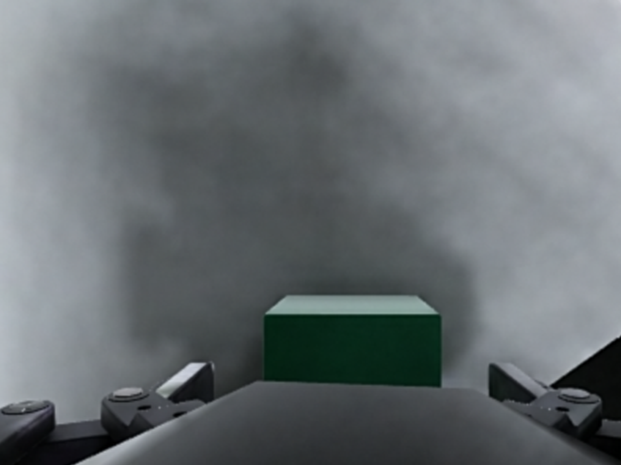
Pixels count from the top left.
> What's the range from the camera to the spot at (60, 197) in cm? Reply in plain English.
By my estimate, the spot at (60, 197) is 19.7 cm from the camera.
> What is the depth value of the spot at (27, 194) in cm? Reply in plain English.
The distance from the camera to the spot at (27, 194) is 19.8 cm.
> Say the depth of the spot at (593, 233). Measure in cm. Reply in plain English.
Measured from the camera, the spot at (593, 233) is 17.9 cm away.
